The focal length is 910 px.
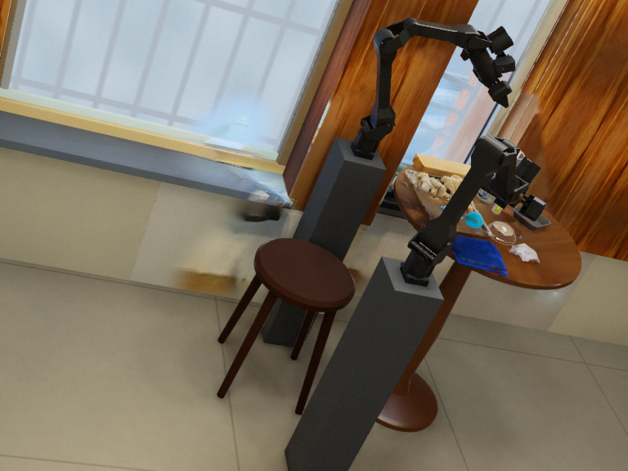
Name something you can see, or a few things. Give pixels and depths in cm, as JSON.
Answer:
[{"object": "stool", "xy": [289, 266], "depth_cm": 272.0}, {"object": "white plastic bag", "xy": [523, 250], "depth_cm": 264.3}, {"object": "blue cloth", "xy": [460, 248], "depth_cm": 251.0}]

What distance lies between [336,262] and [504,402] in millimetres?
971

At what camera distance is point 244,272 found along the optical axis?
320.6 cm

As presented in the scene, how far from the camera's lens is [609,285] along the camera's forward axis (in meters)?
3.778

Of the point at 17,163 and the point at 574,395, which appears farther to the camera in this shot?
the point at 574,395

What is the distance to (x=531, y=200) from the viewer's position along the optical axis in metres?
2.562

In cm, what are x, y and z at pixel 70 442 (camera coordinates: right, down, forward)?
(-66.3, 56.5, 248.1)

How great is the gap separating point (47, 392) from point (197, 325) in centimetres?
62.3

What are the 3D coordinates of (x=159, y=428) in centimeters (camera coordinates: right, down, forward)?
(-44.9, 55.9, 263.9)

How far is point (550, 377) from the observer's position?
11.798ft

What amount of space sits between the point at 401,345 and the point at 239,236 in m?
0.930

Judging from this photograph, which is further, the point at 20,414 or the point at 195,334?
the point at 195,334

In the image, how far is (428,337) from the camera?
9.699 ft

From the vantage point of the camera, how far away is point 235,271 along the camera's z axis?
125.79 inches

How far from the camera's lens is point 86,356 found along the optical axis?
108.99 inches

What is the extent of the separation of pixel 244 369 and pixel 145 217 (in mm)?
595

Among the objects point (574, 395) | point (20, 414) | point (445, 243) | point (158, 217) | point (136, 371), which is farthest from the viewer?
point (574, 395)

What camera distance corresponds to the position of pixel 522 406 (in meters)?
3.369
